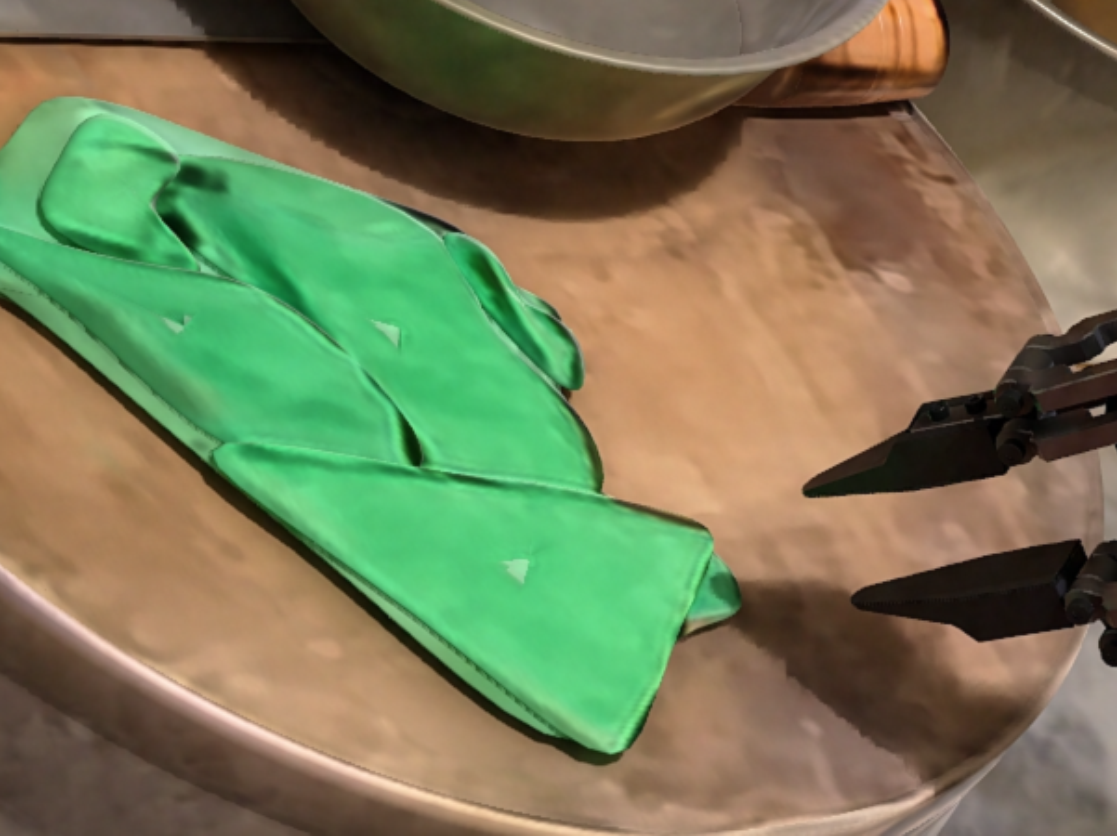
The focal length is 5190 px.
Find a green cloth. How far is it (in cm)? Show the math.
Position in the image: (523, 561)
Edge pixels: (37, 105), (684, 635)
Size in pixels = √((684 - 37)² + (635 - 105)²) = 836 px
Real size ≈ 20.8 cm
Depth = focal length × real size / size in pixels = 5190 × 20.8 / 836 = 129.1 cm
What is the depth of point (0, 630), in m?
1.177
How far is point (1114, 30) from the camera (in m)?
1.735
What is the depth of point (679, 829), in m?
1.230
